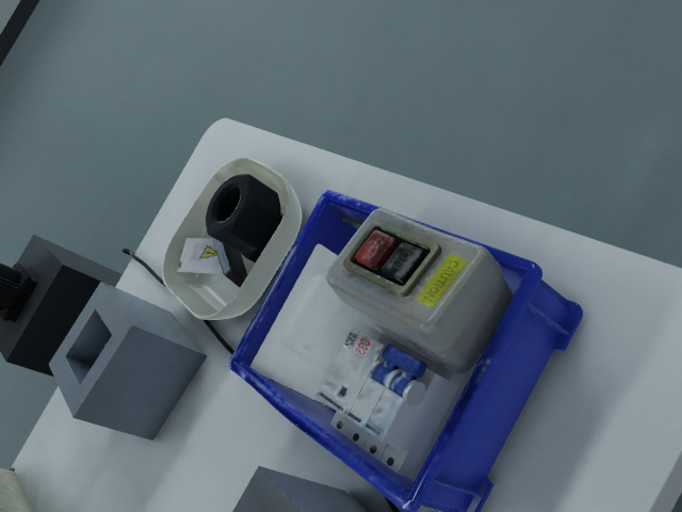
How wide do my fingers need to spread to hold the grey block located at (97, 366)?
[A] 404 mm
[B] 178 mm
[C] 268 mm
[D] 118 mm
D
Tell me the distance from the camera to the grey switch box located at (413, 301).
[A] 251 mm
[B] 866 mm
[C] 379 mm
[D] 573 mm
C
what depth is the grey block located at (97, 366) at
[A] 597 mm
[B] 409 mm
A
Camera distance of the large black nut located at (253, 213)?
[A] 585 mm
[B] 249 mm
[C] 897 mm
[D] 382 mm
A
